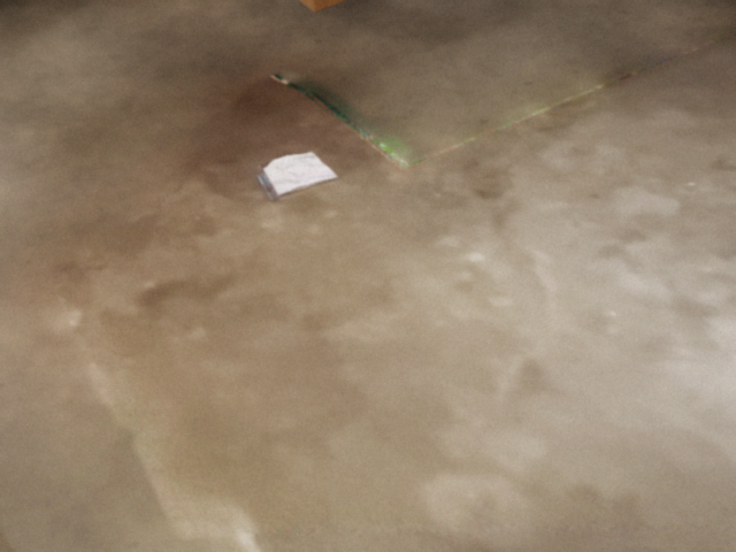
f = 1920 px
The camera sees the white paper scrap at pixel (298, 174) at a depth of 1.9 meters.
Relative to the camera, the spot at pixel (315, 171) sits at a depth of 1.9 meters.
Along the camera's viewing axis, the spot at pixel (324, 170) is 1.9 meters out.
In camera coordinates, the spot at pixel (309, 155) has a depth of 1.9 meters.
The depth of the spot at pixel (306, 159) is 1.9 meters.
